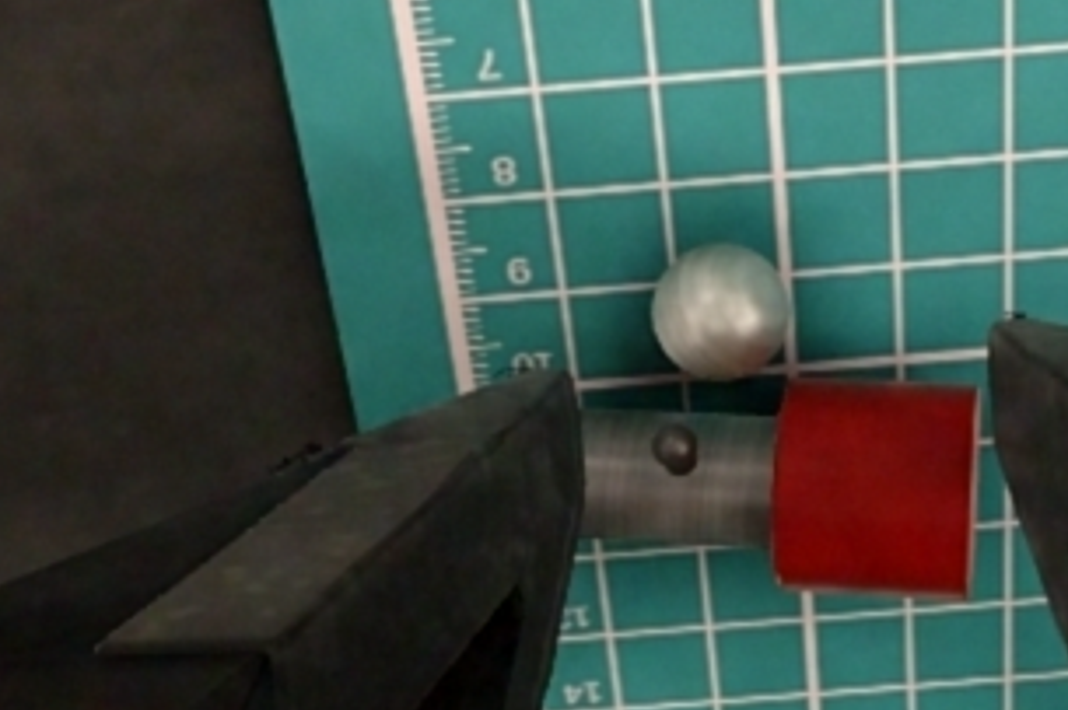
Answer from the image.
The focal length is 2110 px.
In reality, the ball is 1.2 centimetres wide.
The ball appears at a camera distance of 17.7 centimetres.
